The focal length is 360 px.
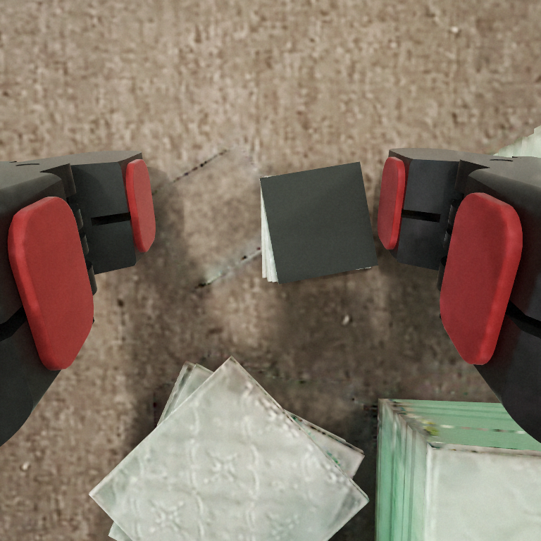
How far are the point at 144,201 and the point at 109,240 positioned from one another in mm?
24

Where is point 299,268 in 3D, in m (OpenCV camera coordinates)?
(0.013, -0.001, 0.163)

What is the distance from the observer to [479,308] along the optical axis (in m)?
0.072

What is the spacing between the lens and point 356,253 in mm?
164

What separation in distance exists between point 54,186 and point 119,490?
14.7cm

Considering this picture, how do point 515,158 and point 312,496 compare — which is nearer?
point 515,158

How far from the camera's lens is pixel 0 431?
63 millimetres

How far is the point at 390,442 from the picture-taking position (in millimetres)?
169

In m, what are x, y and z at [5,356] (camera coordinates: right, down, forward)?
(-0.045, 0.015, 0.061)

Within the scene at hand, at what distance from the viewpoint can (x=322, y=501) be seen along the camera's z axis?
6.48 inches

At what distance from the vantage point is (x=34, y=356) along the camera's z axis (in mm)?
69

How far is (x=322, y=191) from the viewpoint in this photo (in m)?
0.163

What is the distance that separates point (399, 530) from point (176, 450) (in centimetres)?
10.3

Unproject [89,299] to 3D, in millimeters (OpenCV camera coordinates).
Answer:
(-46, 7, 92)

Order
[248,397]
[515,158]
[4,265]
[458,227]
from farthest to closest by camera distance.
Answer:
1. [248,397]
2. [515,158]
3. [458,227]
4. [4,265]

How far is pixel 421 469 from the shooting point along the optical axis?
0.457ft

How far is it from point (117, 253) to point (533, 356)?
124mm

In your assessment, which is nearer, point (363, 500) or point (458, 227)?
point (458, 227)

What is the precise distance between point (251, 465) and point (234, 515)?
0.080 ft

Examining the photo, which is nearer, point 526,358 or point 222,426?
point 526,358

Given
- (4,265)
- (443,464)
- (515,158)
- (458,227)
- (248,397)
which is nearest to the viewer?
(4,265)

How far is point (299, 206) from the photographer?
0.163m

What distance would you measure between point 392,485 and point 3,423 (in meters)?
0.164
